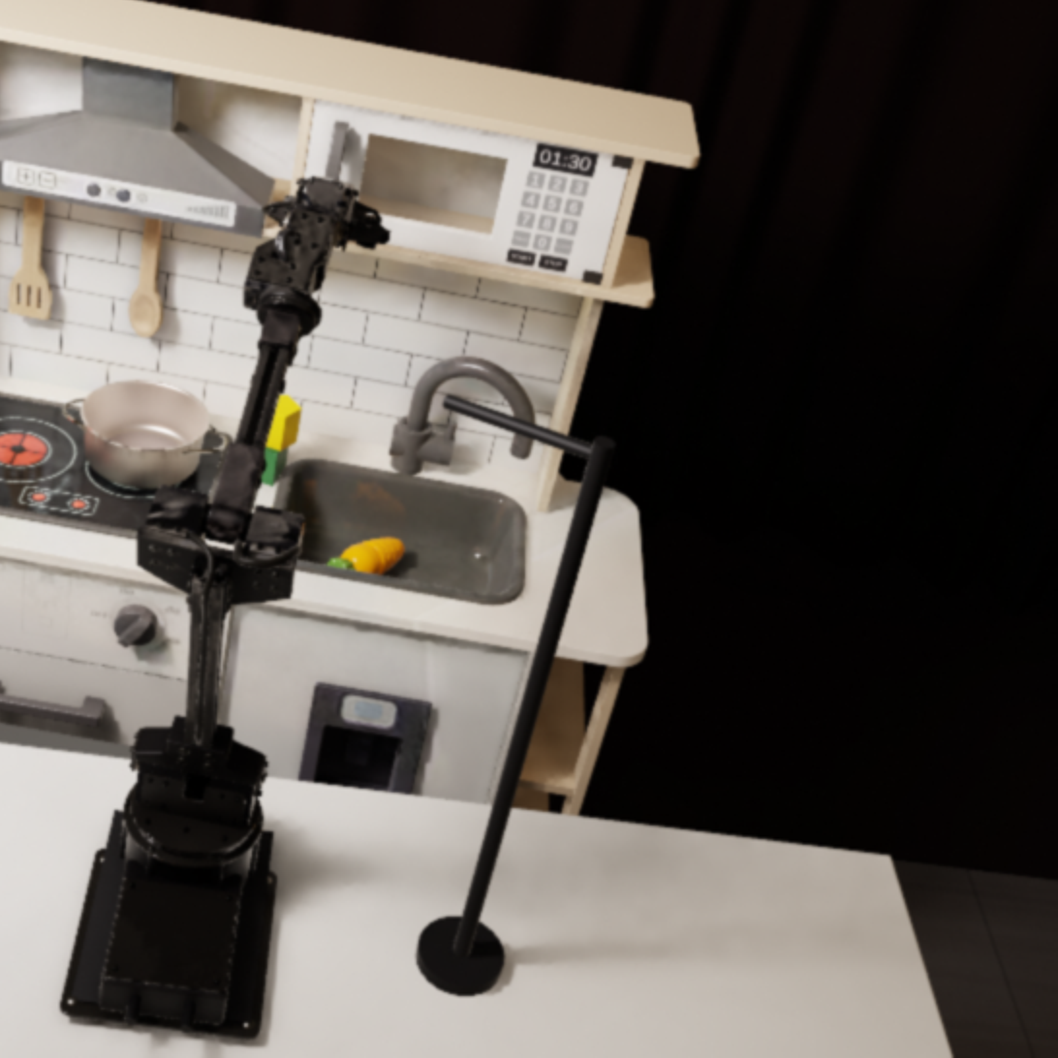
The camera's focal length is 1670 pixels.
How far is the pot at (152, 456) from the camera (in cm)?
163.1
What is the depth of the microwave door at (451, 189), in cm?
144.7
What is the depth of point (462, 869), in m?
1.412
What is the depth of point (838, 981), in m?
1.377
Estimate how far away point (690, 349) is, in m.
2.474
